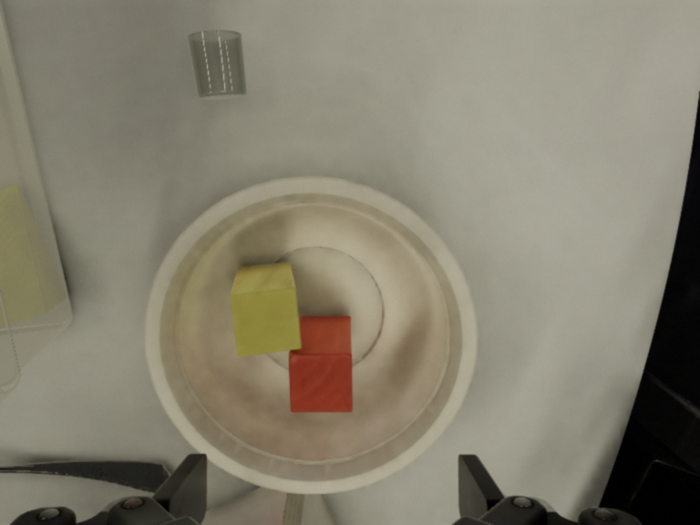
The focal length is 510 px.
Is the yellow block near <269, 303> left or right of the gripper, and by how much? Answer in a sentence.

Compared with the fingertips, the yellow block near <269, 303> sits off to the side by 30 mm left.

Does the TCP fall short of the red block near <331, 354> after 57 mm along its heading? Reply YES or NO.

NO

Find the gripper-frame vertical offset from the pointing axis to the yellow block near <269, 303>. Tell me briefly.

Move 59 mm up.

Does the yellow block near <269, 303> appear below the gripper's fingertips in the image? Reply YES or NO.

NO.

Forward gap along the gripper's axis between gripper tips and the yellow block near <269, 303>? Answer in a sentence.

The yellow block near <269, 303> lies ahead of the gripper tips, along the gripper axis, by 36 mm.

